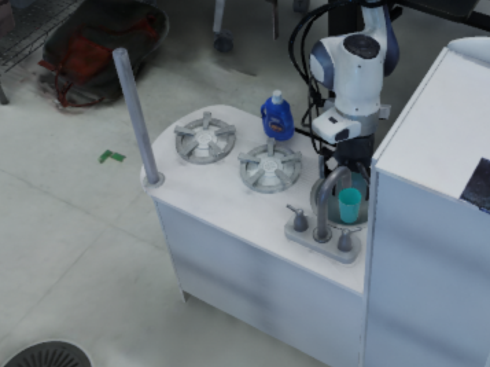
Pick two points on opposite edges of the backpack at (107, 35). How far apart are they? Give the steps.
True size ≈ 43.0 cm
Opposite edges: (58, 101), (135, 0)
Apparent size = √((135 - 58)² + (101 - 0)²) = 127 px
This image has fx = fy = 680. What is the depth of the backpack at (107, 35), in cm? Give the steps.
Distance = focal length · true size / apparent size = 680 · 43.0 / 127 = 230.2 cm
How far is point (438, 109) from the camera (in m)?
1.070
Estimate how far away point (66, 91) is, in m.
2.184
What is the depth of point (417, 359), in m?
1.362
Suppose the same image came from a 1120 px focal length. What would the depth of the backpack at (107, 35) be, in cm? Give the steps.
Distance = focal length · true size / apparent size = 1120 · 43.0 / 127 = 379.2 cm
